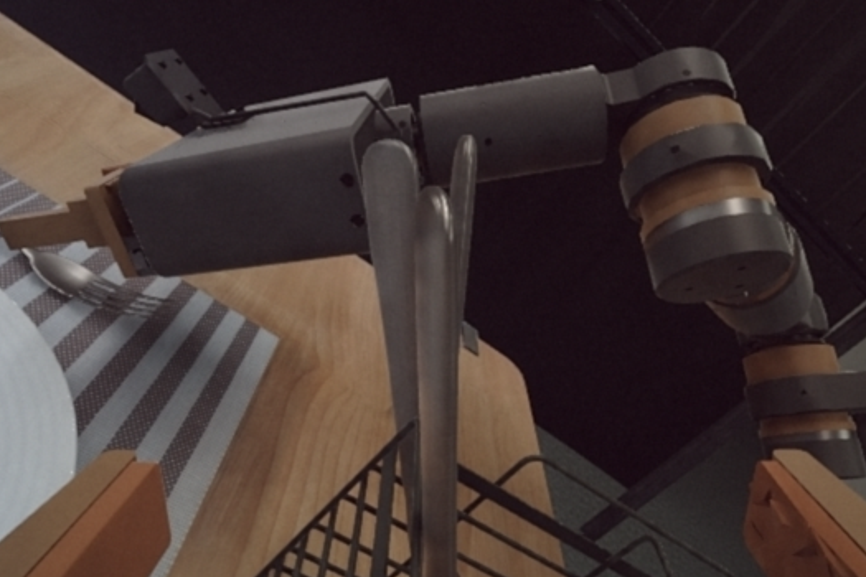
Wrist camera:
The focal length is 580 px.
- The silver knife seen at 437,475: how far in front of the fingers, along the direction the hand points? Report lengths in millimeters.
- 40 millimeters
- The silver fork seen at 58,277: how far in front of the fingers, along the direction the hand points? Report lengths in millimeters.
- 226 millimeters
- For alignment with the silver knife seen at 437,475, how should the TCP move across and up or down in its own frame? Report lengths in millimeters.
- left 3 millimeters, then down 24 millimeters
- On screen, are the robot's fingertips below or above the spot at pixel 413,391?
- below
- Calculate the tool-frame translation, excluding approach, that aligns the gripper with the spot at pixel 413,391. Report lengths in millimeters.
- left 11 millimeters, then down 31 millimeters
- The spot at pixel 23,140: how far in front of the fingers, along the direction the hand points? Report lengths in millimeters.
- 318 millimeters
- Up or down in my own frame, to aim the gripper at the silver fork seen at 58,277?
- down
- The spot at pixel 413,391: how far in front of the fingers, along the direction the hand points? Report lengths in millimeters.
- 91 millimeters
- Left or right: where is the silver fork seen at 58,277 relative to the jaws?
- left
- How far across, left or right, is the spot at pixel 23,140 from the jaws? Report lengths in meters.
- left 0.271 meters
